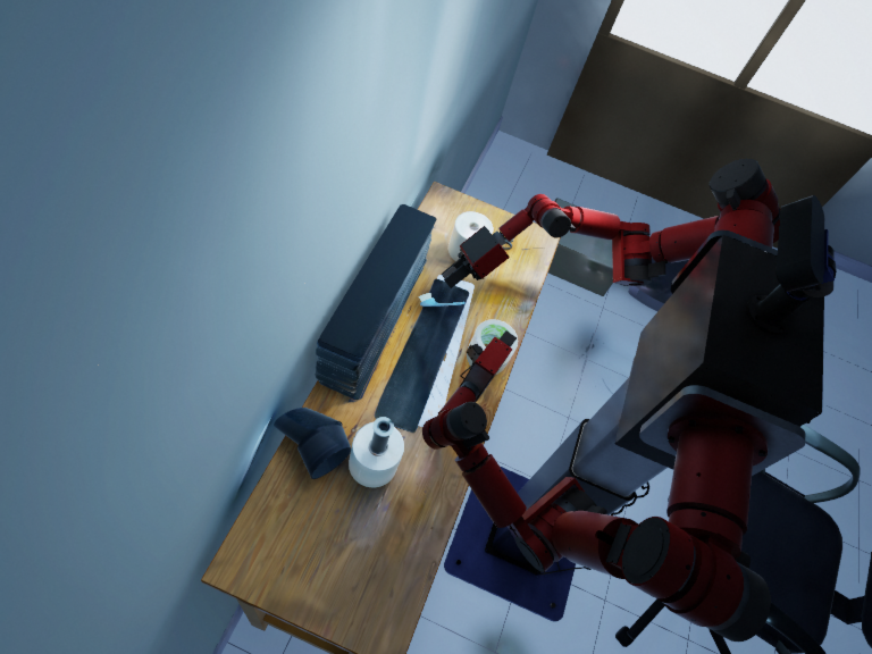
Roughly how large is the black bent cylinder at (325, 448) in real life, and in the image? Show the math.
Actual span: about 9.8 cm
Endpoints: (303, 460), (347, 438)
Span in pixels = sqrt((347 - 303)^2 + (460 - 438)^2) = 49 px
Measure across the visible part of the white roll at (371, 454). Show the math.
Actual span: about 10.0 cm
Endpoints: (350, 450), (399, 461)
Span in pixels = sqrt((399 - 350)^2 + (461 - 450)^2) = 50 px
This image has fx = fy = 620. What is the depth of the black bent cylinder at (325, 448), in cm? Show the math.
Distance = focal length * actual span / span in pixels = 620 * 9.8 / 49 = 124.0 cm
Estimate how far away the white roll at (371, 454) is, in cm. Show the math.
Distance = focal length * actual span / span in pixels = 620 * 10.0 / 50 = 124.0 cm
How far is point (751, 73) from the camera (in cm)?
258.6
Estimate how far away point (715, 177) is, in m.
1.285
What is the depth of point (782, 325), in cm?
95.7
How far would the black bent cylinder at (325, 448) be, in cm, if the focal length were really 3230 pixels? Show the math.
Distance = focal length * actual span / span in pixels = 3230 * 9.8 / 49 = 646.0 cm
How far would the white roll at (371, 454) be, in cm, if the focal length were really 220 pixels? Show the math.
Distance = focal length * actual span / span in pixels = 220 * 10.0 / 50 = 44.0 cm
